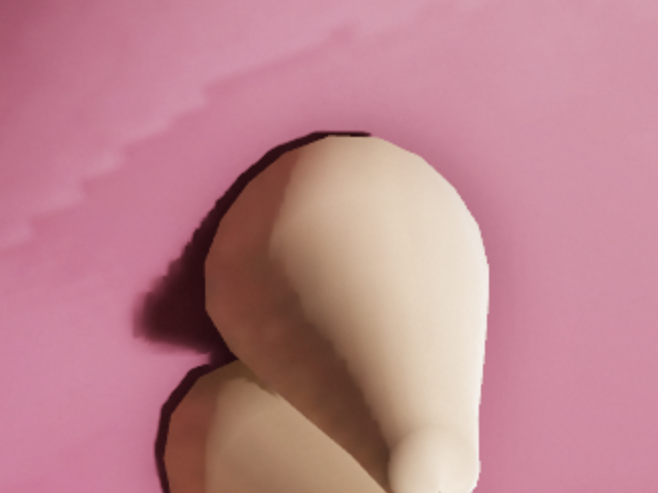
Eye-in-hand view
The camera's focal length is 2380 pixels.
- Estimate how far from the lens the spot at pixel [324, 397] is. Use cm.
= 14.5
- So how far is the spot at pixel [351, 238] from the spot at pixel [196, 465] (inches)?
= 0.9
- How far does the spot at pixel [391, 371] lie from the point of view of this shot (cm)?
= 14.1
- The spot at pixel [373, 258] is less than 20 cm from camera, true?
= yes
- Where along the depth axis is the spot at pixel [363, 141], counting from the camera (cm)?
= 16.4
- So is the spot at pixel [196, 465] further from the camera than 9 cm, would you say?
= yes
